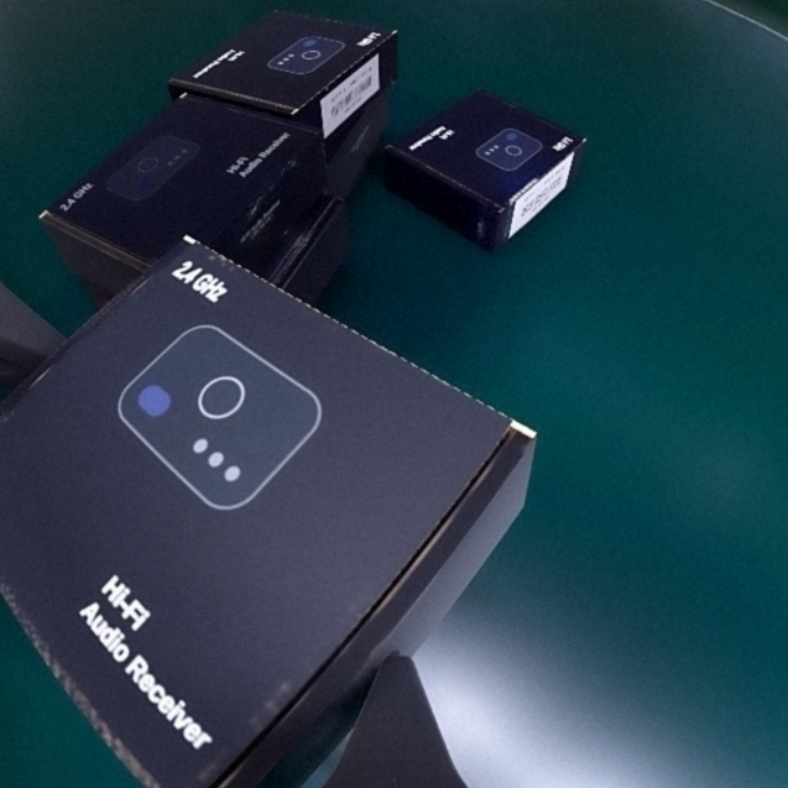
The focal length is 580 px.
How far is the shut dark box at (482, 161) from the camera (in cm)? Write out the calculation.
Actual span ≈ 10.2 cm
Endpoints: (420, 124), (548, 202)
Apparent span = √((548 − 420)² + (202 − 124)²) = 150 px
Distance from the camera = focal length × actual span ÷ apparent span = 580 × 10.2 ÷ 150 = 39.4 cm
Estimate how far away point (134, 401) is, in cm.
11.7
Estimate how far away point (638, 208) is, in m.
0.388
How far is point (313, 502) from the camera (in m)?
0.099
